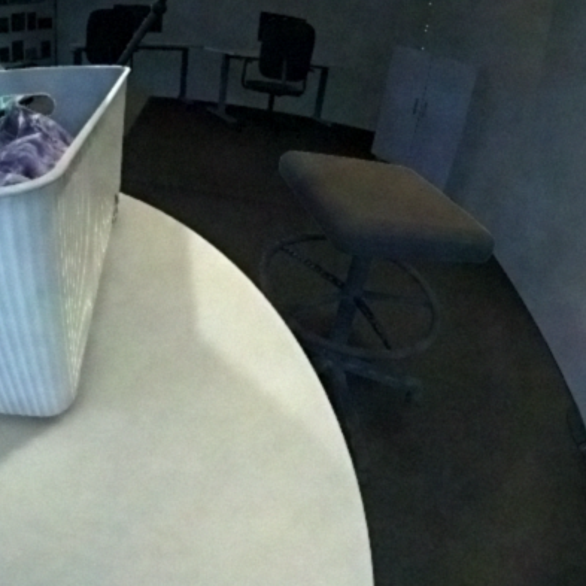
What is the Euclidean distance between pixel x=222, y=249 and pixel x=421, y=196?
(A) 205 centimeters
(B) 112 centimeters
B
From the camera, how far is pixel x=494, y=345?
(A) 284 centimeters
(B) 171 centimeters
B
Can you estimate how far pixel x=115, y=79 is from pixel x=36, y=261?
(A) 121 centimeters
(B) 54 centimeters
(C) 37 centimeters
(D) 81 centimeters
C
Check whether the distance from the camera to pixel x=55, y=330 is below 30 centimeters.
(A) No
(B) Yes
B
